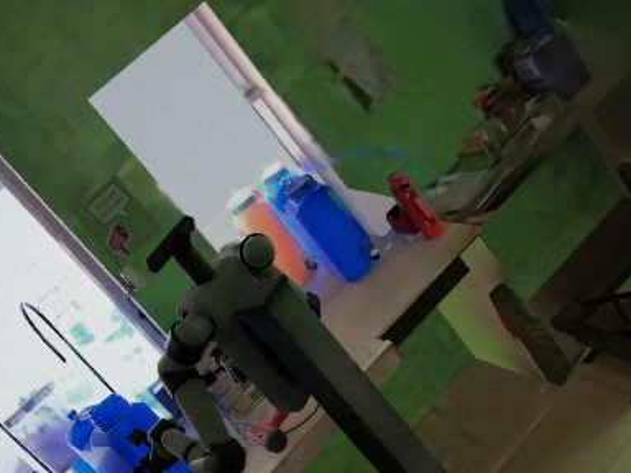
**Question:** How far into the scene is the blue jerrycan at pixel (324,232), counting from the camera?
**Answer:** Roughly 2.91 meters.

**Question:** The red heat gun at pixel (263,436) or the spot at (255,247), which one's closer?
**Answer:** The spot at (255,247).

**Question:** Looking at this photo, what's the depth of the red bottle at pixel (403,189)?
**Answer:** Roughly 2.81 meters.

